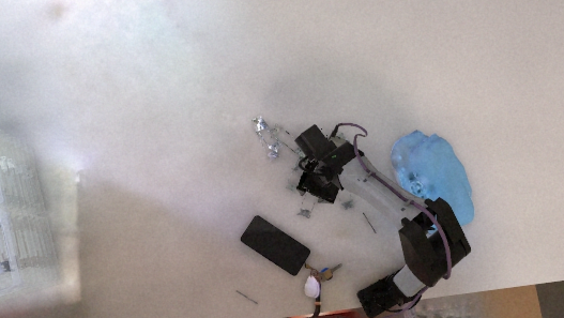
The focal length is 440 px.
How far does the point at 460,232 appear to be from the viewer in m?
0.70

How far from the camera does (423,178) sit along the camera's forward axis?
1097 millimetres

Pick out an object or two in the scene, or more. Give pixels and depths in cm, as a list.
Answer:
- black phone [286, 254]: 106.4 cm

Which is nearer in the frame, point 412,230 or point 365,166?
point 412,230

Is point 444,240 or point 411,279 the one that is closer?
point 444,240

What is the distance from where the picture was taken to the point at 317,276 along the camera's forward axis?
1056 millimetres

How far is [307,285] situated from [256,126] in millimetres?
418

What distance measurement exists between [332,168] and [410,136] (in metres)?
0.43

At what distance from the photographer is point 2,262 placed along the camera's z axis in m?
0.83

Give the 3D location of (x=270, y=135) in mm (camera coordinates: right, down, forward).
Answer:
(-30, -60, 1131)

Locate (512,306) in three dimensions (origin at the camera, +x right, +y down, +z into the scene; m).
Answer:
(0.670, 0.430, 1.235)

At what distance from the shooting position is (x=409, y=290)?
2.920ft

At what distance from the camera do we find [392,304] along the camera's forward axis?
3.445 feet

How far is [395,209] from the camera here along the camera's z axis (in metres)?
0.71

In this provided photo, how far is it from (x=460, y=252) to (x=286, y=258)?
1.527ft

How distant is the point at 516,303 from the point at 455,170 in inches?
18.48

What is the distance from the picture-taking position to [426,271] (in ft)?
2.24

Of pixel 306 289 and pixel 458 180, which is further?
pixel 458 180
